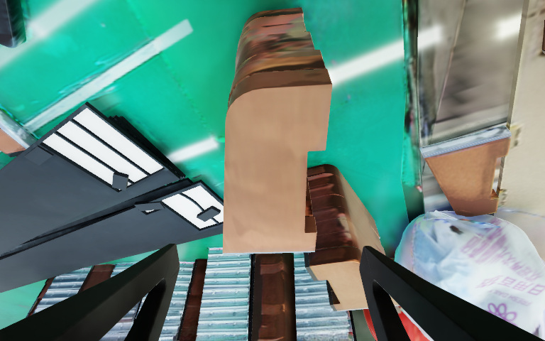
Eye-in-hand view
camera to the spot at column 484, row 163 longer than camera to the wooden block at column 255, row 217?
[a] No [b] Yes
b
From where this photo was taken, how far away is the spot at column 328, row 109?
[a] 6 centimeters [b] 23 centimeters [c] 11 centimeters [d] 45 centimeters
c
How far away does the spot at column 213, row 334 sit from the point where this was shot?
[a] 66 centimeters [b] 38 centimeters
b
